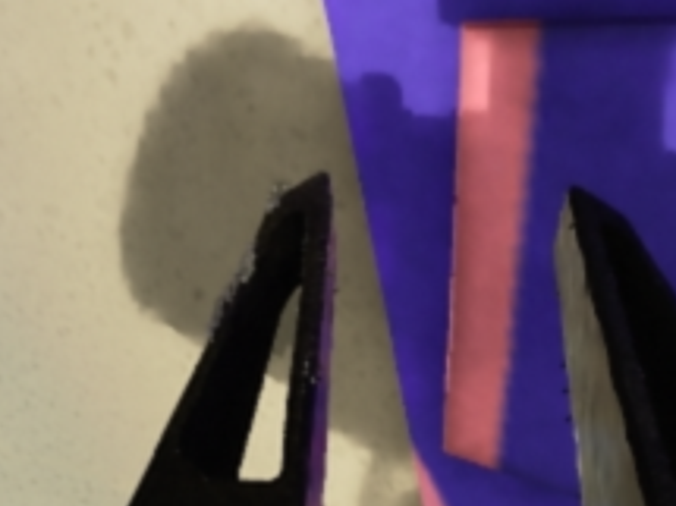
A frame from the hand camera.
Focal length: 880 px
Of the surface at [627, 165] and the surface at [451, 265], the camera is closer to the surface at [627, 165].
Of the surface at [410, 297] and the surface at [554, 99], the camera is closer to the surface at [554, 99].
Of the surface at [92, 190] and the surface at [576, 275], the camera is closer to the surface at [576, 275].
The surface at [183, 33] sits 8 inches from the camera.
